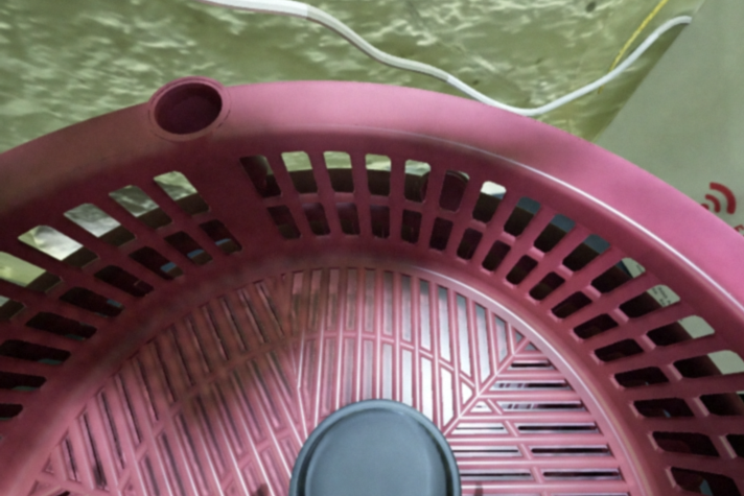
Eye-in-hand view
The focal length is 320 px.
| claw alignment to the white cable at pixel (256, 0) (inches) | left 1; up 5 |
| claw alignment to the point at (361, 261) (inches) | left 0; up 2 |
| claw alignment to the point at (528, 133) (inches) | right 2; up 4 |
| the white cable at pixel (256, 0) approach depth from the jaw tips (inches) | 2 |
| axial distance tip to the point at (361, 261) (inches) | 3 |
| fingertips → the pink plastic basket at pixel (338, 306) (inches) | 3 |
